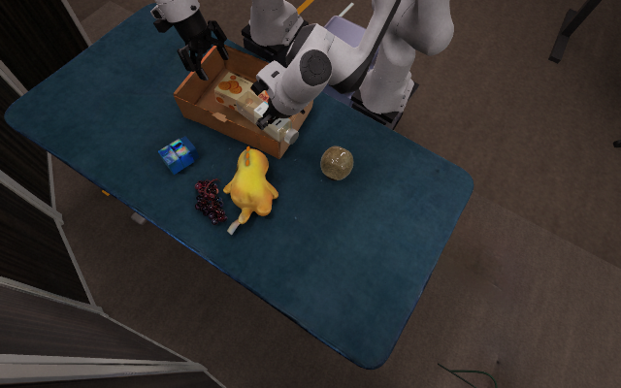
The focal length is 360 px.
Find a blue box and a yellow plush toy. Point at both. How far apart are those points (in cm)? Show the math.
Blue box: at (175, 157), depth ≈ 106.3 cm
Yellow plush toy: at (247, 186), depth ≈ 100.5 cm
Difference across the image ≈ 24.1 cm
Depth difference = 106.3 - 100.5 = 5.8 cm
Straight-line distance = sqrt(difference across the image^2 + depth difference^2) = sqrt(24.1^2 + 5.8^2) = 24.8 cm
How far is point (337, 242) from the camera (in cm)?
105.6
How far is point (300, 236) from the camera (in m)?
1.055
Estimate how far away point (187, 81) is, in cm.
113.0
